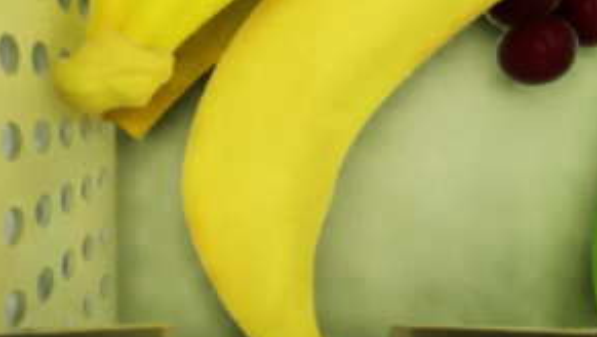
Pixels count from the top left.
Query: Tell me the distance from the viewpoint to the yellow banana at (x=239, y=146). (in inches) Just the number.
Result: 4.8
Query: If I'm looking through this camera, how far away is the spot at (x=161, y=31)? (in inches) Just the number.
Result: 4.4
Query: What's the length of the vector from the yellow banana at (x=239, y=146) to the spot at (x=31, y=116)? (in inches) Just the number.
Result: 1.7
